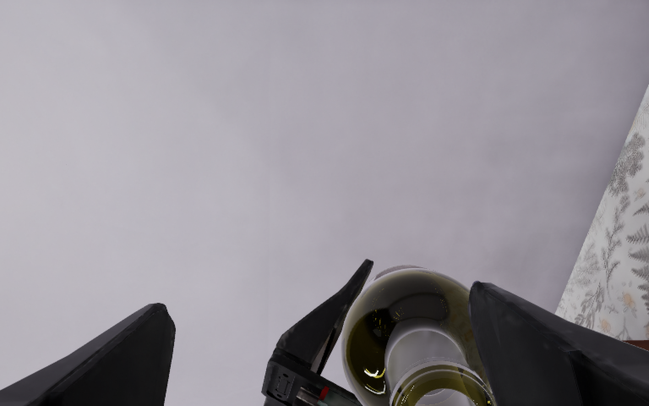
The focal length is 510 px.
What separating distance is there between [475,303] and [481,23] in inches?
18.36

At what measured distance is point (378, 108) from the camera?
582mm

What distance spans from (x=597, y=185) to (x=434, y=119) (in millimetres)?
242

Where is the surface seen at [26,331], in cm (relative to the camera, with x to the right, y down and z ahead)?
(-42.4, 18.4, 73.4)

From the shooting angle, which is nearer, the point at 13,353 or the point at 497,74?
the point at 497,74

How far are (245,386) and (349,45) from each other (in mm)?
563

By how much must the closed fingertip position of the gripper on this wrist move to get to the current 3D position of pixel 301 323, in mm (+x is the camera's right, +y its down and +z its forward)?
(-11, 42, 135)

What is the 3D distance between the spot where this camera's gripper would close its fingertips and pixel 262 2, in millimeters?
437

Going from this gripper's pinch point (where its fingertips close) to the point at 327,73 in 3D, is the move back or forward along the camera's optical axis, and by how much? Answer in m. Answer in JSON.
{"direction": "forward", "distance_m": 0.415}

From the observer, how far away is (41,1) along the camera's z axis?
0.499 m

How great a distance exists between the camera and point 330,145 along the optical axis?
603 mm

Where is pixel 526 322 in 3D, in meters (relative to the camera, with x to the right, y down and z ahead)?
(0.043, 0.025, 0.110)

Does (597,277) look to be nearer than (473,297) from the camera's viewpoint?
No

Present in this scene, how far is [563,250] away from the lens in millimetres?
712

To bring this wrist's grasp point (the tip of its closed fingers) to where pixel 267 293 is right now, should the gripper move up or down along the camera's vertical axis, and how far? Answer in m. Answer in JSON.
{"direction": "down", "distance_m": 0.104}

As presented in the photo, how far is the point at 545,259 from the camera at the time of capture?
2.356 ft

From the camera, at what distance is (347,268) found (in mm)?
705

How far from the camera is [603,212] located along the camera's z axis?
25.25 inches

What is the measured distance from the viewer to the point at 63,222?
2.090ft

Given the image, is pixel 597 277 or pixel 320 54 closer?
pixel 320 54

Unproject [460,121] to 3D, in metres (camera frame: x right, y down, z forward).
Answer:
(0.157, -0.094, 0.597)

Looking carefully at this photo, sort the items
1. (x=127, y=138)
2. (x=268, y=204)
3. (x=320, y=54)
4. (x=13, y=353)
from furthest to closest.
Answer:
(x=13, y=353) → (x=268, y=204) → (x=127, y=138) → (x=320, y=54)

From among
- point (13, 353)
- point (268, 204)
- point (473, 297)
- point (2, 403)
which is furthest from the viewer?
point (13, 353)

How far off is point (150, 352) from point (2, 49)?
20.49 inches

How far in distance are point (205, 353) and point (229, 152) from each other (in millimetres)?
344

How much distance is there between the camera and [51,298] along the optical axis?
2.304 ft

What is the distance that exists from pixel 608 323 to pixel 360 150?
37.1cm
